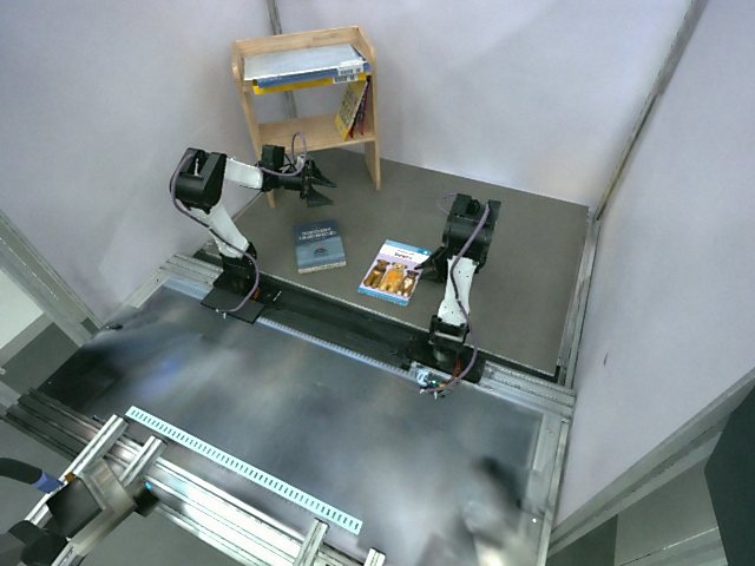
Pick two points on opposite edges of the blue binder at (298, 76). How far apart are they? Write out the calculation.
Physical size ≈ 31.0 cm
Endpoints: (258, 83), (371, 66)
Size in the image = √((371 − 258)² + (83 − 66)²) = 114 px
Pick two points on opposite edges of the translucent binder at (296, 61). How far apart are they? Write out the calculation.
Physical size ≈ 32.8 cm
Endpoints: (244, 69), (357, 53)
Size in the image = √((357 − 244)² + (69 − 53)²) = 114 px
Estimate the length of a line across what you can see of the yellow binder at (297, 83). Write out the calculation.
Physical size ≈ 31.1 cm
Endpoints: (252, 87), (365, 79)
Size in the image = √((365 − 252)² + (87 − 79)²) = 113 px
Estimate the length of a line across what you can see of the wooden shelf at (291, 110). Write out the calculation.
Physical size ≈ 40.2 cm
Endpoints: (244, 113), (377, 107)
Size in the image = √((377 − 244)² + (113 − 107)²) = 133 px
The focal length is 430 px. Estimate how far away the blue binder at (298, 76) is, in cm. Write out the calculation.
Distance = focal length × physical size ÷ size in the image = 430 × 31.0 ÷ 114 = 116.9 cm
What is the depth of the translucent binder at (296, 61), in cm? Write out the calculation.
Distance = focal length × physical size ÷ size in the image = 430 × 32.8 ÷ 114 = 123.7 cm
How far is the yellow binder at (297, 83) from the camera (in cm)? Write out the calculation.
Distance = focal length × physical size ÷ size in the image = 430 × 31.1 ÷ 113 = 118.3 cm
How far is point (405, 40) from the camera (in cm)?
135.8
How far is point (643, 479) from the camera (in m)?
0.598
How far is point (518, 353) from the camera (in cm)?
109.7
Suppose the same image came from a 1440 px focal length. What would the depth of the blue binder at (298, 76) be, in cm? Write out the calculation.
Distance = focal length × physical size ÷ size in the image = 1440 × 31.0 ÷ 114 = 391.6 cm
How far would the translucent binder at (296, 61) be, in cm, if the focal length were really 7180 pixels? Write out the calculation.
Distance = focal length × physical size ÷ size in the image = 7180 × 32.8 ÷ 114 = 2065.8 cm
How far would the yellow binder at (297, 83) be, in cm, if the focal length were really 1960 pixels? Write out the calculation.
Distance = focal length × physical size ÷ size in the image = 1960 × 31.1 ÷ 113 = 539.4 cm
